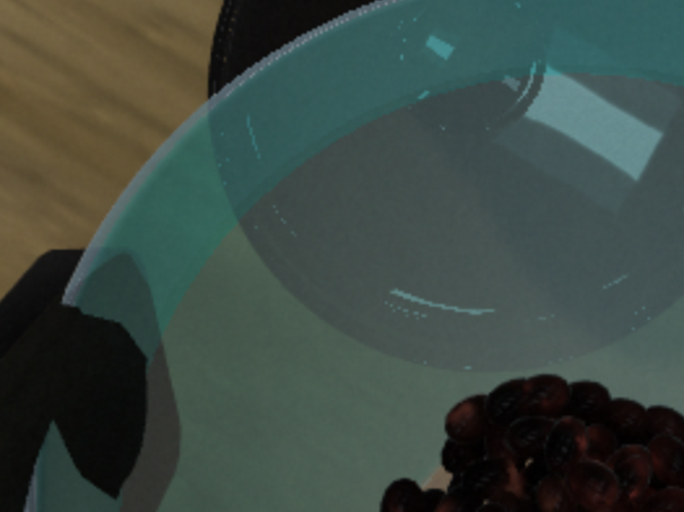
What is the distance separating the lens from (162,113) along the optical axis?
243 millimetres

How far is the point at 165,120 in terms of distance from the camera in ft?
0.80

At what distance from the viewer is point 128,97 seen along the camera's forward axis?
0.25 m

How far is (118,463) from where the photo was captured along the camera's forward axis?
84 mm
